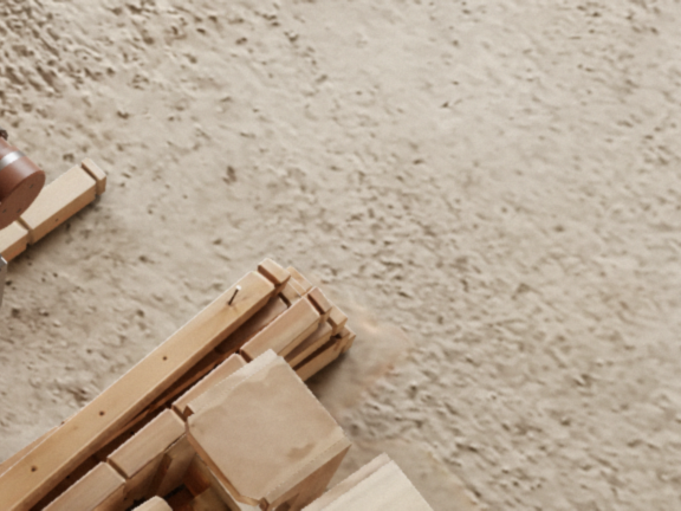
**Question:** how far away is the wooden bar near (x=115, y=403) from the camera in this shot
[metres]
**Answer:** 1.86 m

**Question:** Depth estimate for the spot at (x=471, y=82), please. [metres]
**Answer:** 2.17 m

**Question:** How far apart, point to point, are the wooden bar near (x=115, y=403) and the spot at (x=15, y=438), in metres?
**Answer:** 0.13 m

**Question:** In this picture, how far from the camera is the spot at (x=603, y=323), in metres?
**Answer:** 2.09 m

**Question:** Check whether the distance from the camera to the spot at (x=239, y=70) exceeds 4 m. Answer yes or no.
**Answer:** No

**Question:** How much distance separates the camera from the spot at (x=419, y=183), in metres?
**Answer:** 2.11 m

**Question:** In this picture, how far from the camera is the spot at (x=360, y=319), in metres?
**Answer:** 2.05 m

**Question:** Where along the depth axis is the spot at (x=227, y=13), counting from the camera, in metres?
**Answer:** 2.15 m

